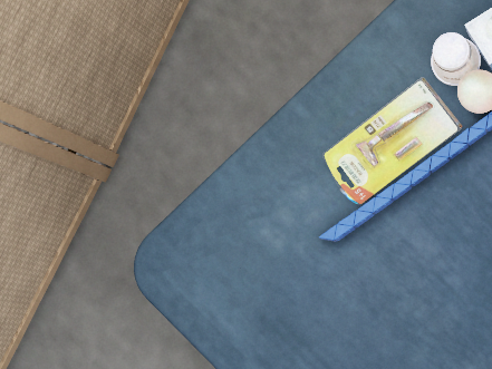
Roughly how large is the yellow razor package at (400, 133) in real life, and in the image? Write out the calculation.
True size ≈ 19.6 cm
Edges: (336, 183), (442, 101)
Size in pixels = sqrt((442 - 336)^2 + (183 - 101)^2) = 134 px
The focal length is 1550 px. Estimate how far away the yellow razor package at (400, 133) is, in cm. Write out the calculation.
Depth = focal length * true size / size in pixels = 1550 * 19.6 / 134 = 226.7 cm
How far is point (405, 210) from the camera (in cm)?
224.5
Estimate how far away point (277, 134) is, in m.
2.28
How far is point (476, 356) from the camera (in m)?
2.20
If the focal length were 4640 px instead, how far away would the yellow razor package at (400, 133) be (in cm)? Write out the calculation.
Depth = focal length * true size / size in pixels = 4640 * 19.6 / 134 = 678.7 cm
